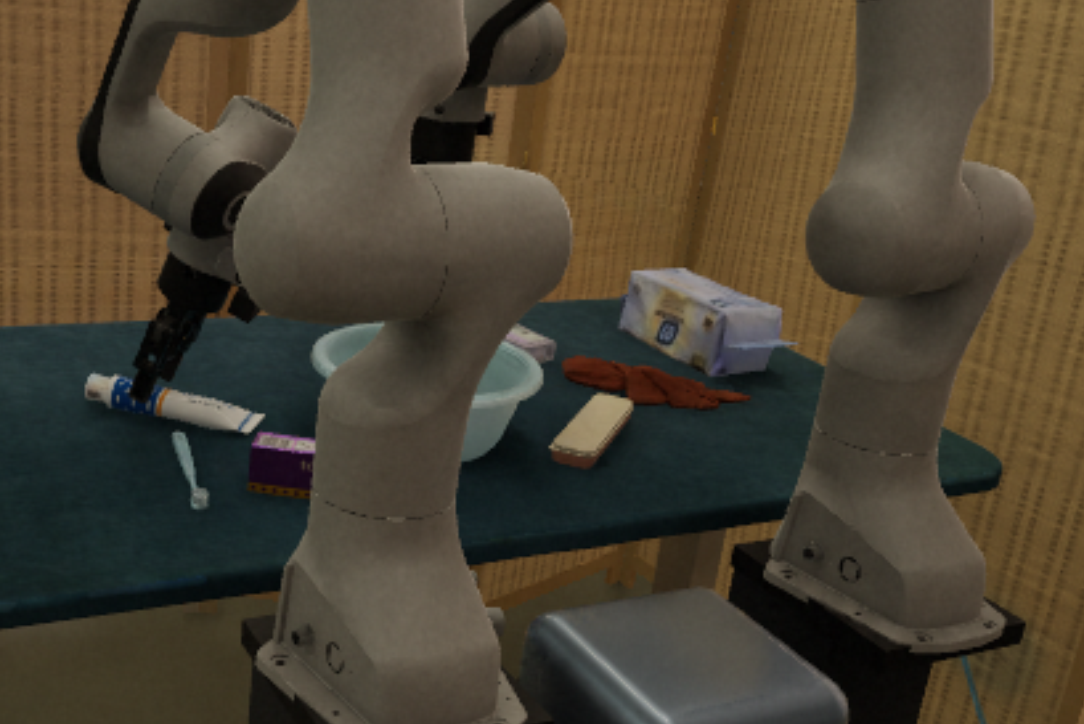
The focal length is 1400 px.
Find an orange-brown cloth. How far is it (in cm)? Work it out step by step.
Pixel: (682, 391)
Edge pixels: (564, 373), (742, 401)
Size in the image = sqrt((742 - 564)**2 + (401 - 373)**2) = 180 px
True size ~ 22.8 cm
Depth = focal length * true size / size in the image = 1400 * 22.8 / 180 = 177.3 cm
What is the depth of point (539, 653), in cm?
117.4
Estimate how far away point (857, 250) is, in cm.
113.4
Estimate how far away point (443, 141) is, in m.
1.578
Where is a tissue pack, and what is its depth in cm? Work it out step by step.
Pixel: (650, 314)
Edge pixels: (628, 294), (770, 353)
Size in the image = sqrt((770 - 628)**2 + (353 - 294)**2) = 154 px
True size ~ 22.2 cm
Depth = focal length * true size / size in the image = 1400 * 22.2 / 154 = 201.8 cm
